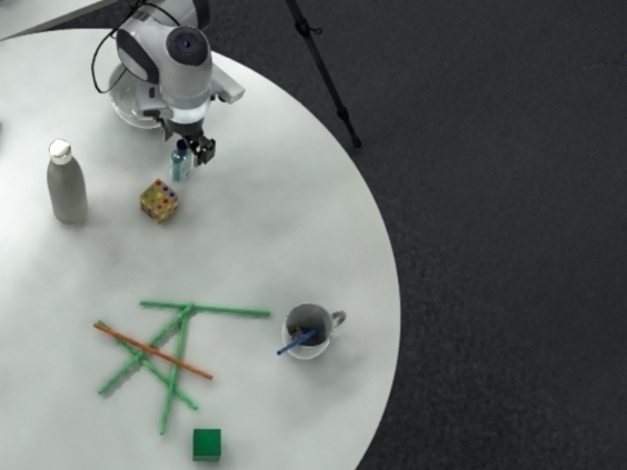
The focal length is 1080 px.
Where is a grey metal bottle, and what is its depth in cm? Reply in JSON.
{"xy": [62, 188], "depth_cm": 196.2}
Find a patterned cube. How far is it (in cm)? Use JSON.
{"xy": [157, 206], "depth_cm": 207.8}
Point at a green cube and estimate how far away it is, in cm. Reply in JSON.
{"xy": [212, 442], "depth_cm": 193.2}
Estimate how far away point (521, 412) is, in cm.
279.6
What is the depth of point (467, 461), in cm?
274.7
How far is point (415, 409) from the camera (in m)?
2.79
